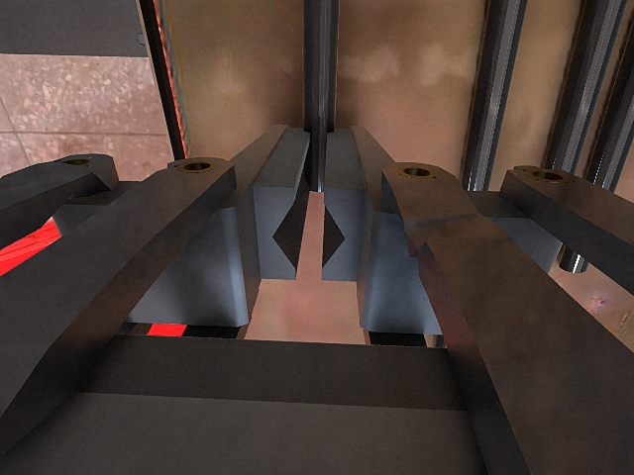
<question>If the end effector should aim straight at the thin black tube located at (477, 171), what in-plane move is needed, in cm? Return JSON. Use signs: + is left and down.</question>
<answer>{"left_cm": -5.8, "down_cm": 0.5}</answer>
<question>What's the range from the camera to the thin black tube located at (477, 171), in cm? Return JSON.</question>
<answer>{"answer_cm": 11.7}</answer>
